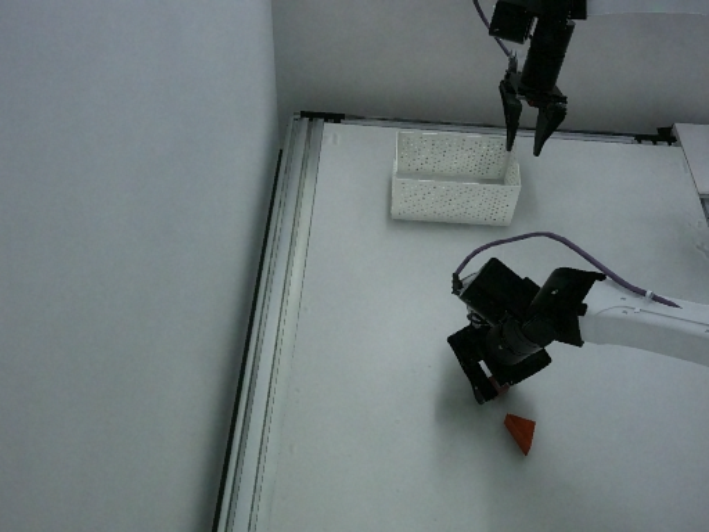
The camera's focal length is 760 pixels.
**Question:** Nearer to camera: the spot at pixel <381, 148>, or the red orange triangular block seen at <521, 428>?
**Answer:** the red orange triangular block seen at <521, 428>

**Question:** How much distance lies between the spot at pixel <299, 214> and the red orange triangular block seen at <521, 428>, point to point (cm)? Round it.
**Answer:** 55 centimetres

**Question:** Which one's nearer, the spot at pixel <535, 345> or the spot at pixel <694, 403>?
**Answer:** the spot at pixel <535, 345>

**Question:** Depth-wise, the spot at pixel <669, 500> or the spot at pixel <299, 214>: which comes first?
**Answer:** the spot at pixel <669, 500>

